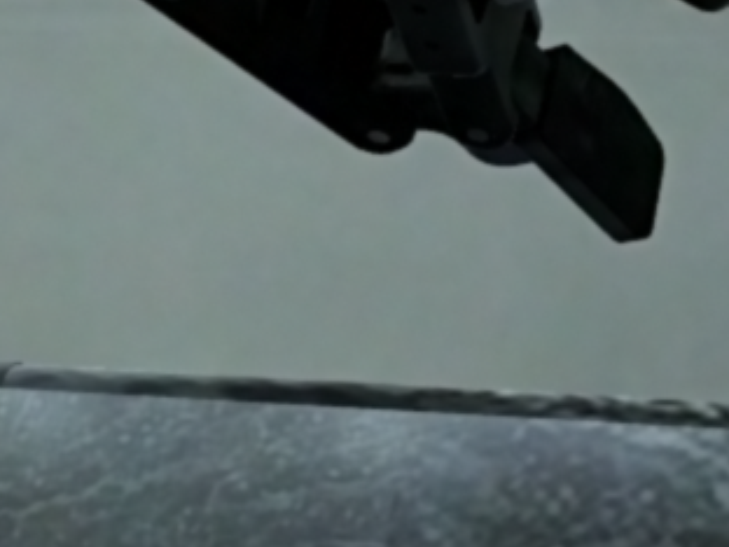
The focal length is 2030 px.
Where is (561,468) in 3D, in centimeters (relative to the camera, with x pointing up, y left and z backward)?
(-4.9, -5.0, -51.3)

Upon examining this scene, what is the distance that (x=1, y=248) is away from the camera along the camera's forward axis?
5.432ft

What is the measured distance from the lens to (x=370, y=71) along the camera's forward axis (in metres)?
0.367

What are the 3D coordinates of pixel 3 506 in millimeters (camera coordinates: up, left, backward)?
(-62, 96, -544)

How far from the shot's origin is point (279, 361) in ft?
5.085

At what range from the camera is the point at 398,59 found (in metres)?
0.362

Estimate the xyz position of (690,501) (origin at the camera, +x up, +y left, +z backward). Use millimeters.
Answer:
(-56, -80, -502)

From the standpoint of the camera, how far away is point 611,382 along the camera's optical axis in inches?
58.27

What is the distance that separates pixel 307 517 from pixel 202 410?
0.044m

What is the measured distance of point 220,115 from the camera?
1669 mm

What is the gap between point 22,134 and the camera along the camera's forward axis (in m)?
1.705

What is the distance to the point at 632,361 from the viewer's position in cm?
148.4

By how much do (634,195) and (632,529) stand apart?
14.9 centimetres

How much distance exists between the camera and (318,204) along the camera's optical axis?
160.7cm
